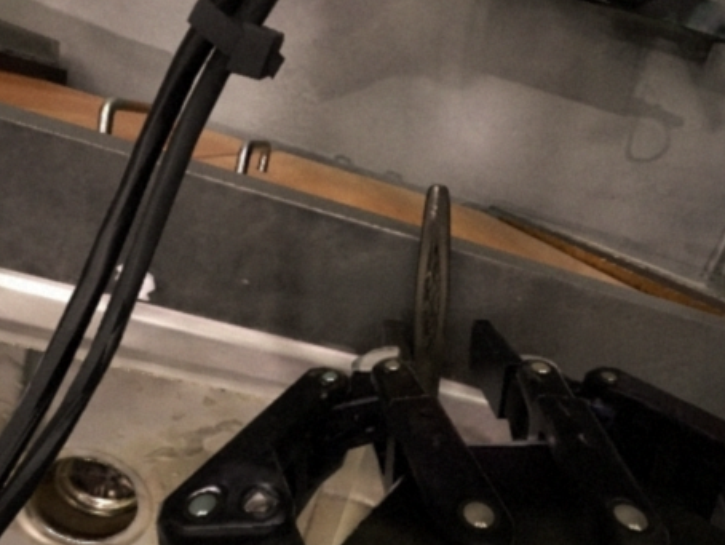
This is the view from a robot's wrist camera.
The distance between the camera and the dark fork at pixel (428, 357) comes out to 182 mm.
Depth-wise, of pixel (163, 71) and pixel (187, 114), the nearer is pixel (187, 114).
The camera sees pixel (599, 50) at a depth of 943 mm.
